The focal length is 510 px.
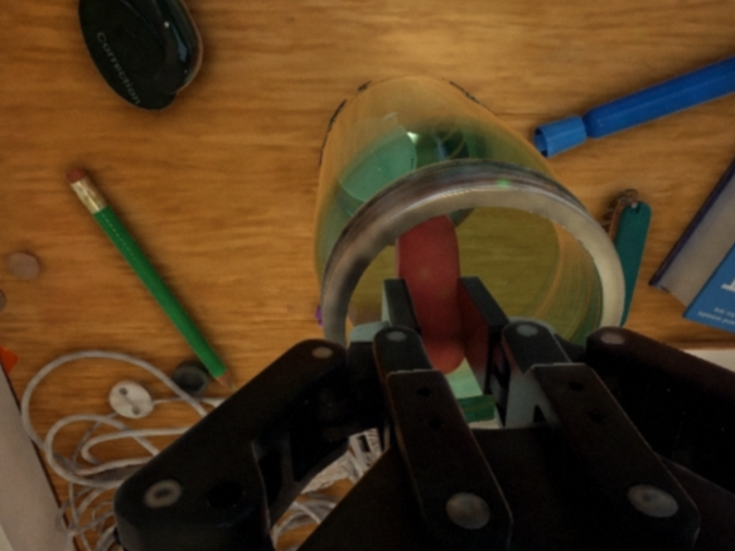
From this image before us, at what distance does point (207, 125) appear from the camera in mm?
279

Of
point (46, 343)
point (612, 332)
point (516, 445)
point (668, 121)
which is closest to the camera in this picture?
point (516, 445)

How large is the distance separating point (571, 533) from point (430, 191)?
8.1cm

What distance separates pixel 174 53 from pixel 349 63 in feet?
0.285

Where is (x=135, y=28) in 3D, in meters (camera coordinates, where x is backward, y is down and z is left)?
(-0.237, -0.116, 0.109)

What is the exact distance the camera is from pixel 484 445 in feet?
0.302

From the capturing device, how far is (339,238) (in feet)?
0.482

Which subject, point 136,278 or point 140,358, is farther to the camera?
point 140,358

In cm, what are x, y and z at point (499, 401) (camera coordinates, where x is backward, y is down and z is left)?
(-13.1, 3.2, -3.4)

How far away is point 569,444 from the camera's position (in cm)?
8.5

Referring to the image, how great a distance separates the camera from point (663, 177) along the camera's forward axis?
308 mm

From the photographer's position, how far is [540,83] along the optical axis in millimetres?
278

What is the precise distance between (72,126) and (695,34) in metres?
0.335

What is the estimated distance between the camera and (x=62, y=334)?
1.107ft

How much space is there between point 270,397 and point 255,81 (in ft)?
0.703

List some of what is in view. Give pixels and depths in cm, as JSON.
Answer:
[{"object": "blue marker", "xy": [667, 91], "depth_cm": 26.8}, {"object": "dark green tape dispenser", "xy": [154, 32], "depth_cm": 23.9}, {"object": "white disc", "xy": [138, 402], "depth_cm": 35.9}, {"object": "green pencil", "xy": [184, 328], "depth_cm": 32.7}, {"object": "coin", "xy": [18, 267], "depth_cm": 31.0}]

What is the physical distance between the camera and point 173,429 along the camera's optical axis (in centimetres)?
33.3

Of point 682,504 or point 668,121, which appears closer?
point 682,504
